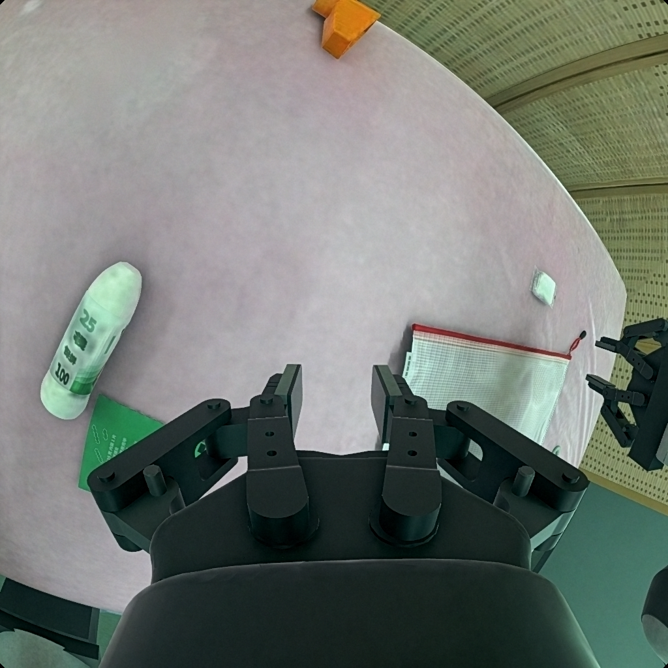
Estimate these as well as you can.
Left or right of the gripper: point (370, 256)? right
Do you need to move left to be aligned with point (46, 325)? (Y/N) Y.
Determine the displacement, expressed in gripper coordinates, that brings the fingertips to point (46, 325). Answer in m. left 0.209; up 0.026; forward 0.024
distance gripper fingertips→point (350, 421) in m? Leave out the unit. 0.137
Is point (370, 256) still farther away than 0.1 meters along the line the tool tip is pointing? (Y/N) Y.
